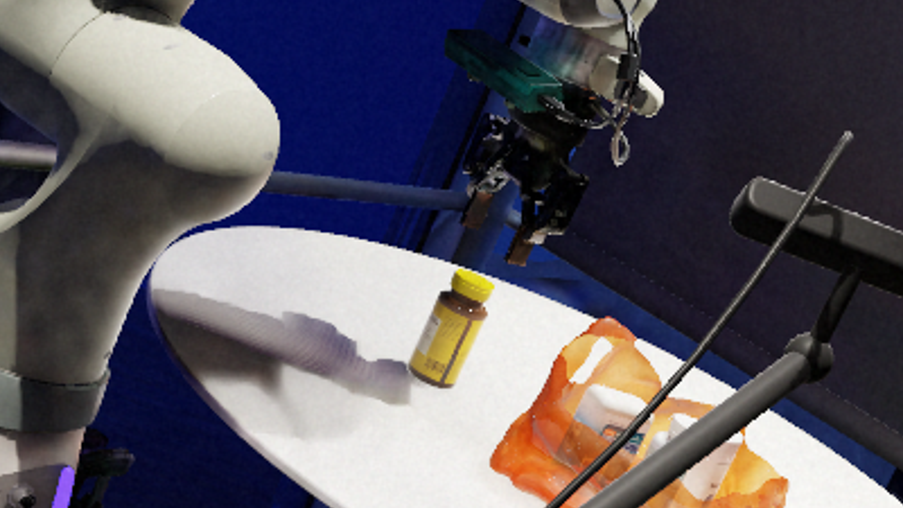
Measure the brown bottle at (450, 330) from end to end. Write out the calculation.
Real size ≈ 9.1 cm
Endpoints: (426, 383), (467, 296)
Size in pixels = √((467 - 426)² + (383 - 296)²) = 96 px
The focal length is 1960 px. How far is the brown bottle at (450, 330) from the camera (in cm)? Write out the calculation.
Distance = focal length · real size / size in pixels = 1960 · 9.1 / 96 = 185.8 cm
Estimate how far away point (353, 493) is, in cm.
151.8
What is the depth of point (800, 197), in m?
1.272
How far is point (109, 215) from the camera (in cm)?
123.0
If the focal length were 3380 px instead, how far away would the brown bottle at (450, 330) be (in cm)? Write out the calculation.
Distance = focal length · real size / size in pixels = 3380 · 9.1 / 96 = 320.4 cm
